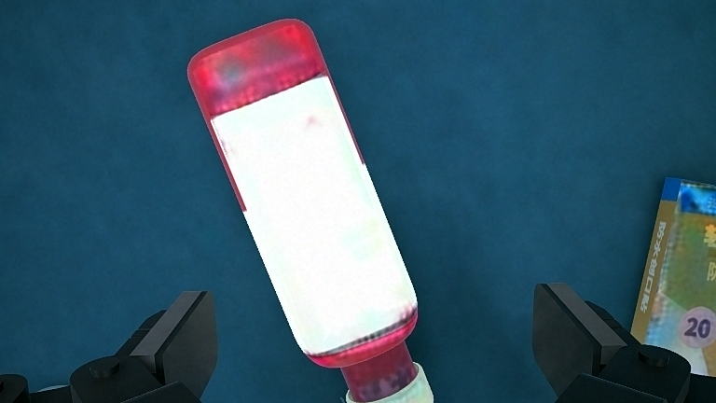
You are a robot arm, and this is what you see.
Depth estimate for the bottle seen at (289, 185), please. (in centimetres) approximately 22.6 cm
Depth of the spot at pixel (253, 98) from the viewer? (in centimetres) approximately 22.3 cm
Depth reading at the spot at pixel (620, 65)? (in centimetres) approximately 27.5 cm
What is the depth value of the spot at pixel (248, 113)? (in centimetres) approximately 22.3 cm
